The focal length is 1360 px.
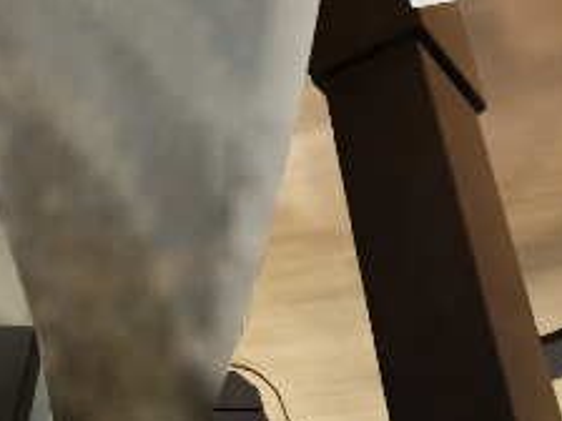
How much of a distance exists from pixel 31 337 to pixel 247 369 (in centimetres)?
152.6

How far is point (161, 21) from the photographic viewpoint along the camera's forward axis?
10.2 centimetres

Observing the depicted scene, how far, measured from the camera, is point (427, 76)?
611 millimetres

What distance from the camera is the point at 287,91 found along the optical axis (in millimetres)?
92

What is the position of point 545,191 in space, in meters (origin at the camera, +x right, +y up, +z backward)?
(0.272, 0.020, -1.441)

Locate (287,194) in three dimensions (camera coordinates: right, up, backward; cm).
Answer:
(0.6, 1.7, -138.9)

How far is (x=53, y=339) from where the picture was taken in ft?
0.407

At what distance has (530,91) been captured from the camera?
130.4cm

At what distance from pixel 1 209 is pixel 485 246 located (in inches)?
18.17

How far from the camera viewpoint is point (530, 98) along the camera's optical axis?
131.3 centimetres

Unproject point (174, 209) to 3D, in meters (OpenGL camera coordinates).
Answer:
(-0.008, 0.000, -0.102)

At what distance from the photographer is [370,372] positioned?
67.45 inches

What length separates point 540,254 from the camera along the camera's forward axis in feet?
5.046

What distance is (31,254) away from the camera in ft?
0.409
